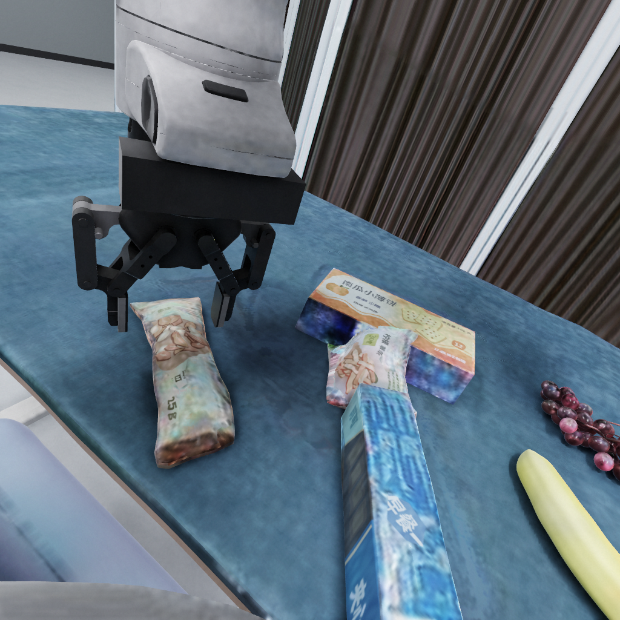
Prompt: Need the farther of the blue box at (399, 539) and the dark red grapes at (564, 415) from the camera.
Response: Of the blue box at (399, 539) and the dark red grapes at (564, 415), the camera is farther from the dark red grapes.

Prompt: Between the yellow banana at (553, 501) and the orange biscuit box at (358, 300), what's closest to the camera?
Response: In the depth comparison of the yellow banana at (553, 501) and the orange biscuit box at (358, 300), the closer one is the yellow banana.

Prompt: How far away does the point at (70, 212) sit from the point where this was shot, in millimetres?
Response: The z-distance from the camera to the point at (70, 212) is 525 millimeters.

